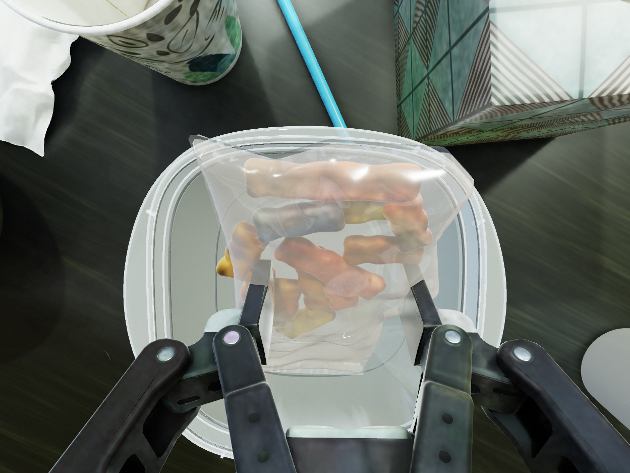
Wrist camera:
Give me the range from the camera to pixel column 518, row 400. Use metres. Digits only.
0.105
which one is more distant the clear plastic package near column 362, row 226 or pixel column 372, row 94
pixel column 372, row 94
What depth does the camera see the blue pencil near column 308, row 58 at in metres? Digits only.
0.222
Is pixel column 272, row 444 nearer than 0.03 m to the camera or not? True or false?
false
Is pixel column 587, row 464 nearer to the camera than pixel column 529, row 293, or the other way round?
pixel column 587, row 464
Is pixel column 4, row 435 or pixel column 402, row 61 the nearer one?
pixel column 402, row 61
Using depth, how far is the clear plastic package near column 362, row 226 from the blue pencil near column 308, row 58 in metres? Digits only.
0.155
